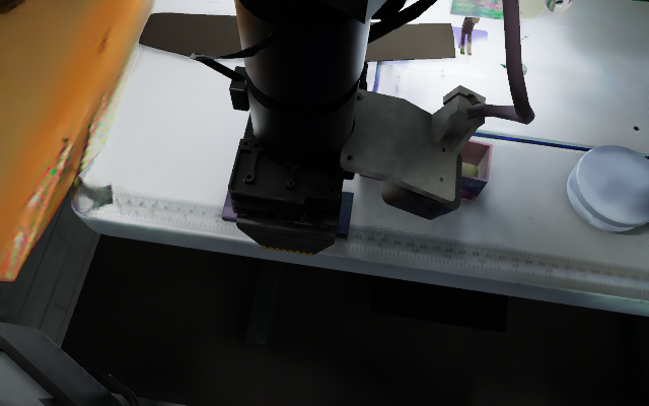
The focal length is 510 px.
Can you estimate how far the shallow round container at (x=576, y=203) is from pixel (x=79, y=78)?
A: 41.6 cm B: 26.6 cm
A: 41.6 cm
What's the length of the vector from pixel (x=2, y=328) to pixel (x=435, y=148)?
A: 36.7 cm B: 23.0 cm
B: 23.0 cm
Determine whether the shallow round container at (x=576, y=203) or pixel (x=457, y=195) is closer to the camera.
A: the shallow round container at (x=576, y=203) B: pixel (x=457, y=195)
B: pixel (x=457, y=195)
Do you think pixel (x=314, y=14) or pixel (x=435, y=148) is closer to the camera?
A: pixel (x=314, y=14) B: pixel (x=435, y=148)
A: pixel (x=314, y=14)
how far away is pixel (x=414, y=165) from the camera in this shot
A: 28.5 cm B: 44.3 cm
A: 28.5 cm
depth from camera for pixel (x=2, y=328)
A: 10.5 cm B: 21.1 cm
B: 21.1 cm
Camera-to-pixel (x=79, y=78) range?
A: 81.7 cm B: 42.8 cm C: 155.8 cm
B: 42.8 cm
